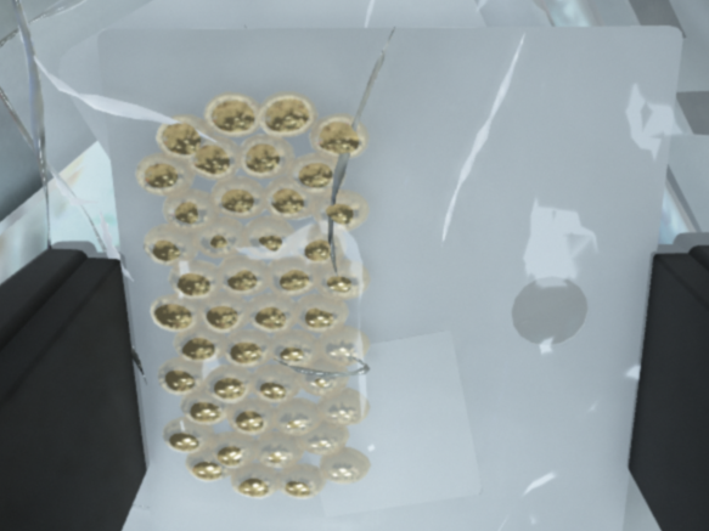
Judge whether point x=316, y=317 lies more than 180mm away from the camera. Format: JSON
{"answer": false}
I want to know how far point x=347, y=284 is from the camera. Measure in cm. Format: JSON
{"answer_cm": 7.1}
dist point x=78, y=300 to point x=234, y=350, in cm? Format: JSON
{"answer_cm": 1.6}
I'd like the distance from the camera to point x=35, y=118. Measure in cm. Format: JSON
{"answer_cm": 6.9}
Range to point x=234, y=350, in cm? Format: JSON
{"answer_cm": 7.4}
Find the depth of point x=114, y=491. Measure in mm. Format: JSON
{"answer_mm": 69}
